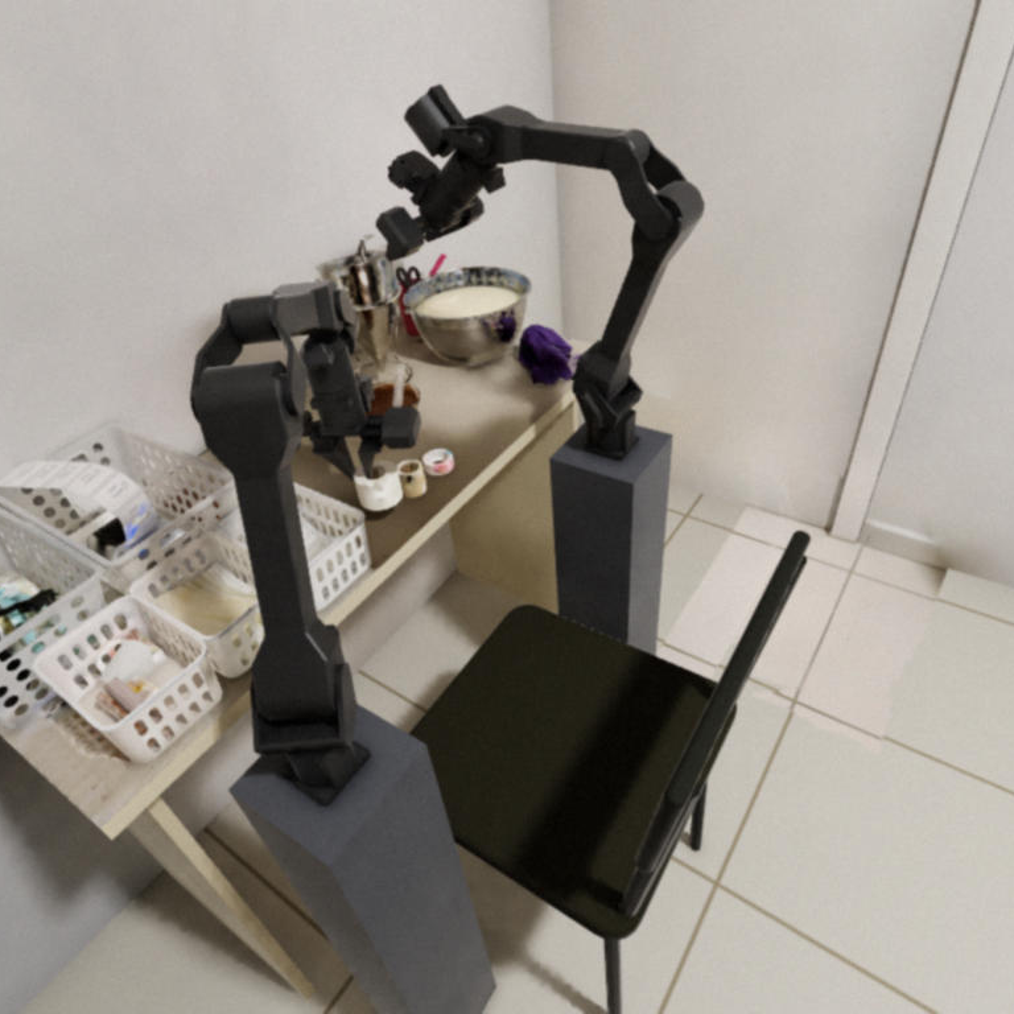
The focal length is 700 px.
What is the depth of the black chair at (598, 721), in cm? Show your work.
Actual size ≈ 39.6 cm
Endpoints: (470, 660), (710, 774)
Apparent size = √((710 - 470)² + (774 - 660)²) = 266 px
Distance from the camera = focal length · actual size / apparent size = 700 · 39.6 / 266 = 104.2 cm
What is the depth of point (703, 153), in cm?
156.3
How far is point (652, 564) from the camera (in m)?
1.206
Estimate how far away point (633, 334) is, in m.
0.931
